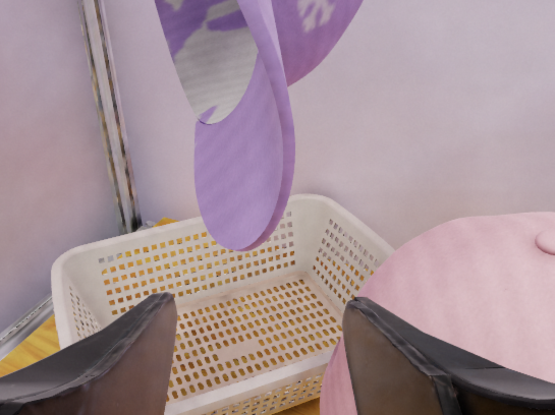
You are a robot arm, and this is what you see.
For the next grasp on point (198, 112), shift left or shift right?
left
What's the depth of the purple hat located at (240, 46) in this frame? Roughly is fine.
30 cm
would 26 cm of forward travel leave the gripper short of point (198, 112)
no
Tell me how much farther the gripper must advance to line up with point (532, 259). Roughly is fine.
4 cm
